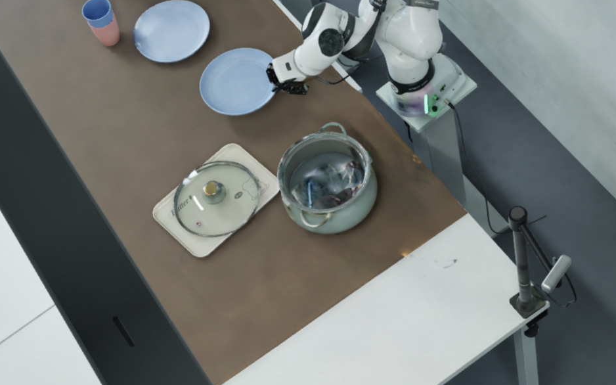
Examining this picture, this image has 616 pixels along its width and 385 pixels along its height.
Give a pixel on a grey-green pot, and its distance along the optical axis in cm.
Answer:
(301, 216), 362.6 cm

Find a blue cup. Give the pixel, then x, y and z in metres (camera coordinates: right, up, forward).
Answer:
(94, 12), at (-0.610, 0.515, 4.123)

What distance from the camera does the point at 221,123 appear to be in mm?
3972

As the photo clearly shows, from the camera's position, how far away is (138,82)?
4.092 m

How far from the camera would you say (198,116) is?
3.996 metres

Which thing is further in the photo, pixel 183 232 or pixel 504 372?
pixel 504 372

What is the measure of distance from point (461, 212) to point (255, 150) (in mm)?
594

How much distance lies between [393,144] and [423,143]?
15.06 inches

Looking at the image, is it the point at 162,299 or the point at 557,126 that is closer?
the point at 162,299

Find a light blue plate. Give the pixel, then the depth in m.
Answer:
(251, 90), 3.930 m

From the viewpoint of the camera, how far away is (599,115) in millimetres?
4213

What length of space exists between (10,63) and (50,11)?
0.673ft

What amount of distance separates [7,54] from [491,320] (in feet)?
5.432

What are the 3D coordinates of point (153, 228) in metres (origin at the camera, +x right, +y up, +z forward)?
(-0.411, -0.095, 3.836)

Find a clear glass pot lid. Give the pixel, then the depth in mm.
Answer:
(226, 201), 3785 mm

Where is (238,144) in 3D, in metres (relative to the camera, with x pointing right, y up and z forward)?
(-0.190, 0.131, 3.927)

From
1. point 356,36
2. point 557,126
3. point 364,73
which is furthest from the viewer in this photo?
point 364,73

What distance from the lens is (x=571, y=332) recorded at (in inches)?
168.90

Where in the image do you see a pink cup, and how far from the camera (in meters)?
(109, 33), 4.116 meters

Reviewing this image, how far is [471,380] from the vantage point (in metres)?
4.267

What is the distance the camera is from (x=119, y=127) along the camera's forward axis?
4022 millimetres

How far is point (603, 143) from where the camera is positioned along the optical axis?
4.311m
